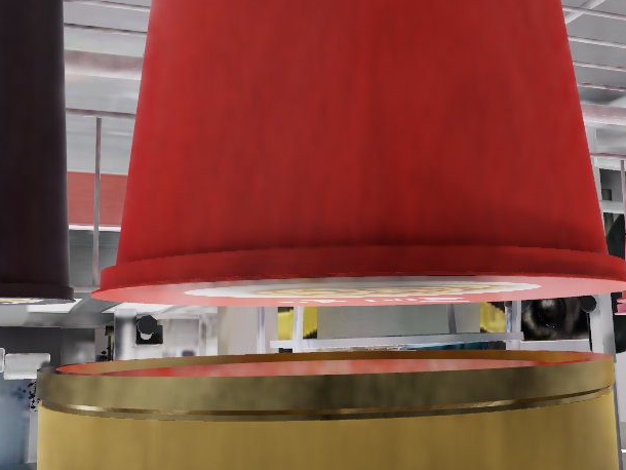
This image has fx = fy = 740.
Operator: Would you say the surface at (428,403) or the surface at (234,1) is farther from the camera? Reply in plain English.
Robot: Of the surface at (428,403) and the surface at (234,1), the one farther from the camera is the surface at (234,1).
Operator: Would you say the surface at (553,184) or the surface at (116,9) is farther from the camera? Reply in plain English.
Robot: Of the surface at (553,184) and the surface at (116,9), the one farther from the camera is the surface at (116,9).
Operator: Would you say the surface at (406,63) or the surface at (231,448) is farther from the camera? Reply in plain English.
Robot: Of the surface at (406,63) and the surface at (231,448), the one farther from the camera is the surface at (406,63).
Operator: Checking: how far is the surface at (552,467) from my camera right now? Reply in plain English.
Robot: The depth of the surface at (552,467) is 7.2cm.
Operator: Find the distance between the surface at (552,467) and the surface at (116,9). Reply in plain English.
Robot: The Euclidean distance from the surface at (552,467) to the surface at (116,9) measures 101.9cm.
Operator: Taking depth into account, what's the distance between the surface at (428,403) and the surface at (234,1)? Reply in plain English.
Robot: A straight line from the surface at (428,403) to the surface at (234,1) would be 8.4cm long.
